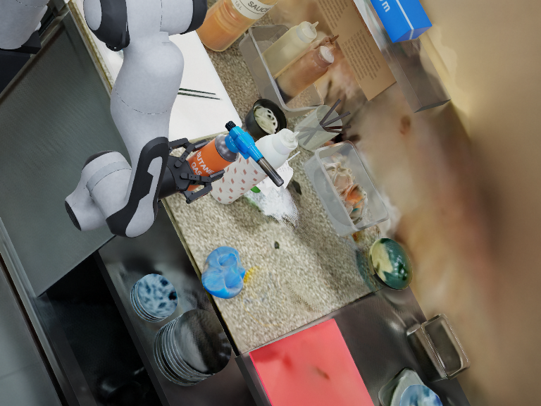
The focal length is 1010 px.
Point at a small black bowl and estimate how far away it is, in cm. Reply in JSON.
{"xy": [250, 125], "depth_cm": 247.1}
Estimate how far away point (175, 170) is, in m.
2.12
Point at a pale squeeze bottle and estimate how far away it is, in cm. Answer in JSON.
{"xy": [287, 48], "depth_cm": 249.2}
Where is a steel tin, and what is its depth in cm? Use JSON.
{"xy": [442, 342], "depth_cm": 255.5}
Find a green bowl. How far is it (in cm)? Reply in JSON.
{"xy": [399, 269], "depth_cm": 258.7}
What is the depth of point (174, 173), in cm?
211.3
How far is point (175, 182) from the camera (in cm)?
209.3
